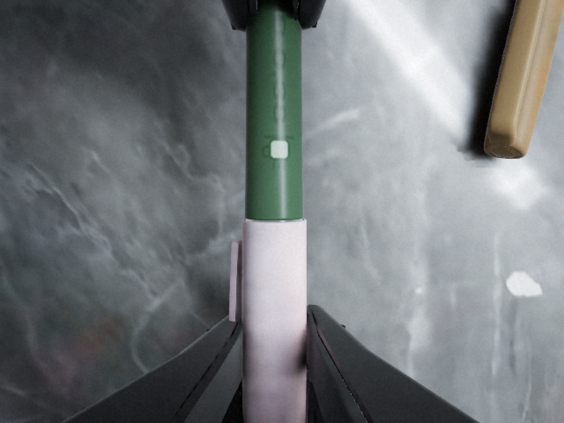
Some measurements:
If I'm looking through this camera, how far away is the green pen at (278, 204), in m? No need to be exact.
0.07
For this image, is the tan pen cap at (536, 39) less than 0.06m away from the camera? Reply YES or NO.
NO
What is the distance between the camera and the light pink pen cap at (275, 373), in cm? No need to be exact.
7
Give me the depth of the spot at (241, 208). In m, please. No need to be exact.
0.12
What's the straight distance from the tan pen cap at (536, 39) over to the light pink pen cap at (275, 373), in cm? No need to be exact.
12
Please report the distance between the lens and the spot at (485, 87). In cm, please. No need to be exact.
12
